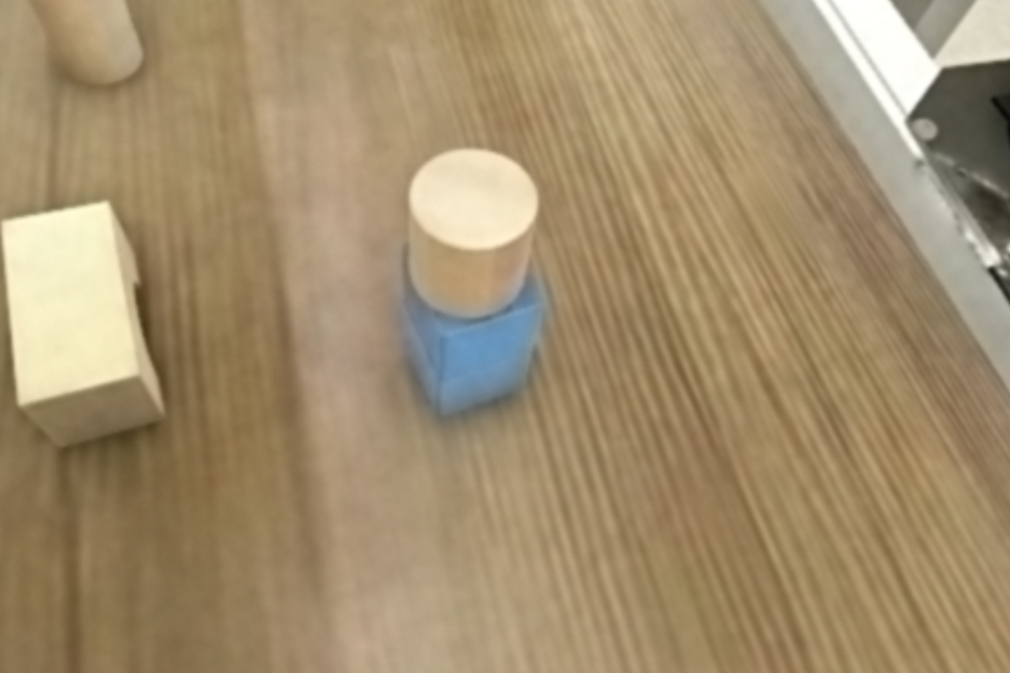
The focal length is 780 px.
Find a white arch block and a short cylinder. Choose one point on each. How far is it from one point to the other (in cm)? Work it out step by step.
White arch block: at (68, 255), depth: about 21.8 cm
Short cylinder: at (466, 237), depth: about 16.6 cm
Offset across the image: about 11.4 cm
Depth offset = 21.8 - 16.6 = 5.2 cm
Total distance = sqrt(offset across the image^2 + depth offset^2) = sqrt(11.4^2 + 5.2^2) = 12.5 cm
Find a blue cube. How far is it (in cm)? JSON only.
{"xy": [457, 389], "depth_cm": 22.2}
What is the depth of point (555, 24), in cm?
33.5
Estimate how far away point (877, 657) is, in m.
0.212
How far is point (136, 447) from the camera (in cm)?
22.0
